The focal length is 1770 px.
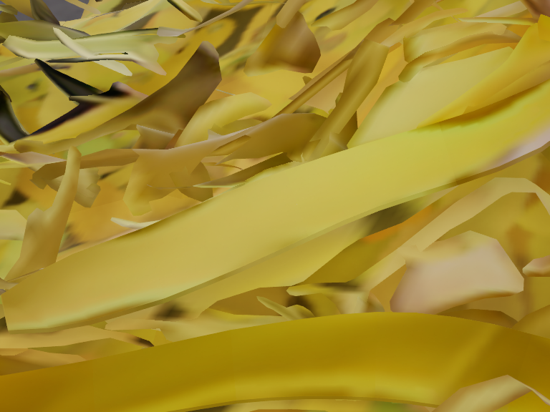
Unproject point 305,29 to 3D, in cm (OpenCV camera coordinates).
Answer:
(1.2, -6.7, 67.5)

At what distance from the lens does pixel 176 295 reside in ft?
1.729

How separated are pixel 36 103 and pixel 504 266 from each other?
1.022ft

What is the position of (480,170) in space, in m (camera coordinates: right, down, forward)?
(0.061, -0.010, 0.525)

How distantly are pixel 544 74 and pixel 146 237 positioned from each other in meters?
0.133

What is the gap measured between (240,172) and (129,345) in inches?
2.59

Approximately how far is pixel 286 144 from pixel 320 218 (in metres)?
0.047

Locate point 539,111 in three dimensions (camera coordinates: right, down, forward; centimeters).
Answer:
(8.0, -2.8, 53.4)

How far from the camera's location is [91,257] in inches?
21.35

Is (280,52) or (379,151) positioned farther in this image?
(280,52)

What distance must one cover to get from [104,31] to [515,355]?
42.3 centimetres

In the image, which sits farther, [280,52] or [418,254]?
[280,52]

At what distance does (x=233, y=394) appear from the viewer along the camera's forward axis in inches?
19.63

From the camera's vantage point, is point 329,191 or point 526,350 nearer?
point 526,350

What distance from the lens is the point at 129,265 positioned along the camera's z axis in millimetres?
537

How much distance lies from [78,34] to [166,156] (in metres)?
0.213

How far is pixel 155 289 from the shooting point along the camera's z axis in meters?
0.529

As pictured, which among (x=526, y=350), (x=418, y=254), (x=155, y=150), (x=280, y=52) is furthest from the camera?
(x=280, y=52)

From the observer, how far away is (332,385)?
498 millimetres

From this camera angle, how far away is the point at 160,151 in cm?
60.1

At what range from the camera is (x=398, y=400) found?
495 millimetres

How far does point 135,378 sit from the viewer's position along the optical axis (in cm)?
50.5

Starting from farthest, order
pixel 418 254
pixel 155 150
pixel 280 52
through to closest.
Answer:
pixel 280 52, pixel 155 150, pixel 418 254
